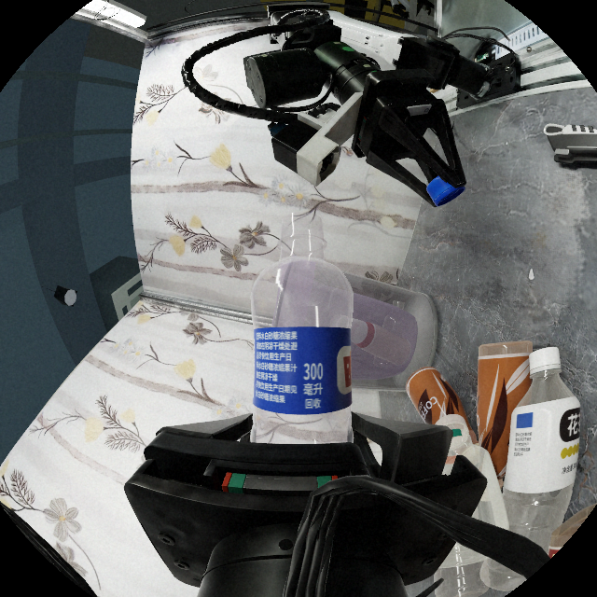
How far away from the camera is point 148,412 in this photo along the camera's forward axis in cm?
53.0

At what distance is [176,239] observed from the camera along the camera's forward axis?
0.790m

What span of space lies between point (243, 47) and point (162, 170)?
475 mm

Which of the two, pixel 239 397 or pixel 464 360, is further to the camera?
pixel 239 397

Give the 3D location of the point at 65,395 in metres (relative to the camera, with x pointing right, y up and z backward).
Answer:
(-0.698, -0.289, -0.476)

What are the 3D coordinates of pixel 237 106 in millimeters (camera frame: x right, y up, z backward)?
(-48, 151, -152)

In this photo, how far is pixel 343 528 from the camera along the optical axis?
0.132 feet

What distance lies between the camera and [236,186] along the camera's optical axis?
0.682 meters

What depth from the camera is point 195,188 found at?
69.5 centimetres

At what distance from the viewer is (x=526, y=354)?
0.150 m

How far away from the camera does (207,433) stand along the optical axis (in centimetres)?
7.3

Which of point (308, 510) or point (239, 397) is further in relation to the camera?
point (239, 397)

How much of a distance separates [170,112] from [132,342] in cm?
77.9

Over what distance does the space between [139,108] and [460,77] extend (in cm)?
91.8

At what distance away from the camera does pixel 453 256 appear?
0.375m

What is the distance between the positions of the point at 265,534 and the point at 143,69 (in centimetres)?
108.8
